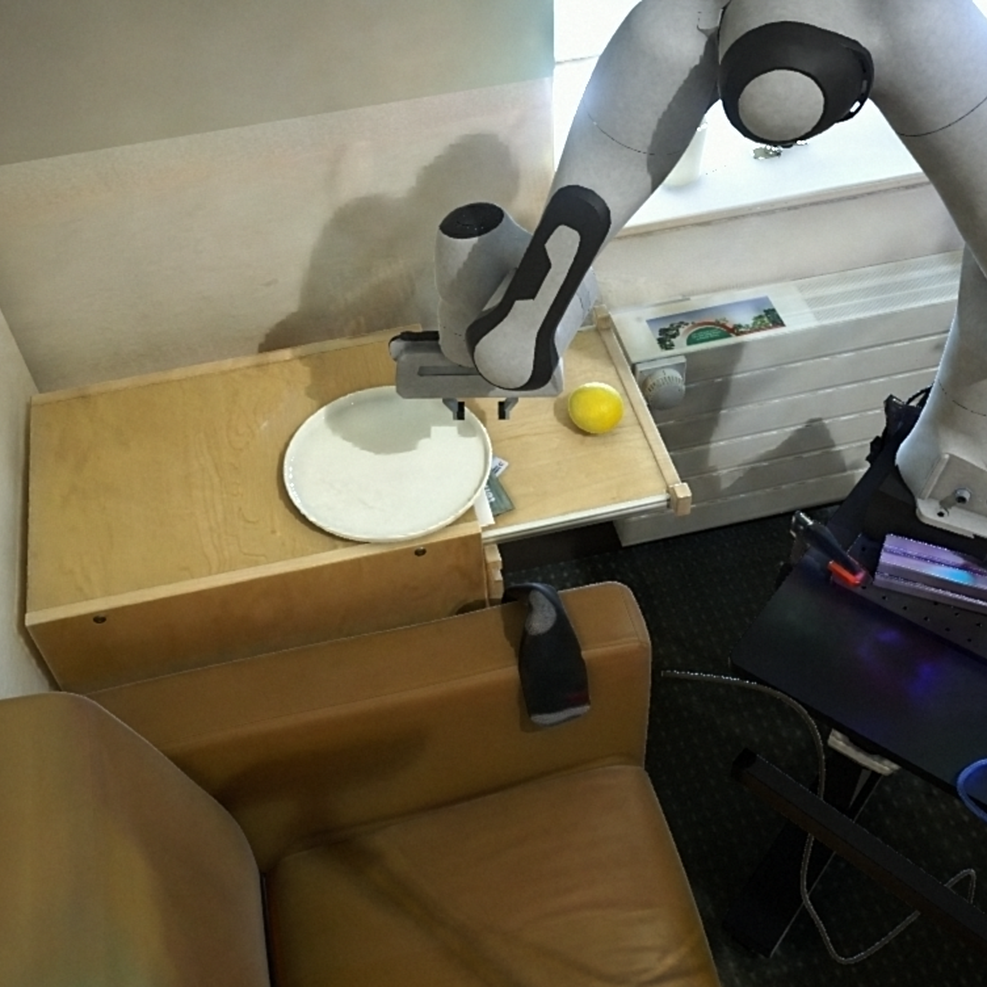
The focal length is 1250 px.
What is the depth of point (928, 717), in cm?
133.3
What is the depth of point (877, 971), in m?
1.89
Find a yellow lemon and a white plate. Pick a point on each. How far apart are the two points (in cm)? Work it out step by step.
Yellow lemon: at (600, 412), depth ≈ 164.4 cm
White plate: at (345, 471), depth ≈ 159.9 cm
Difference in the image plane ≈ 34.0 cm
Depth difference = 164.4 - 159.9 = 4.5 cm
Total distance = √(difference in the image plane² + depth difference²) = √(34.0² + 4.5²) = 34.3 cm
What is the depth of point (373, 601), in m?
1.58
